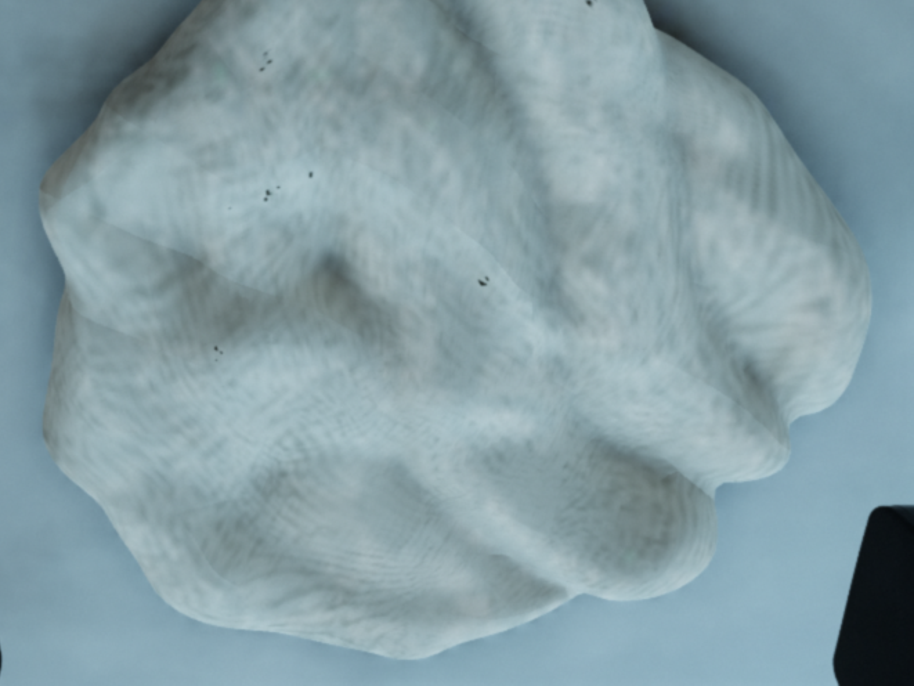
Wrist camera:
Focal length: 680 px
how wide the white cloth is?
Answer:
15.2 cm.
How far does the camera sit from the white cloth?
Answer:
13.2 cm.
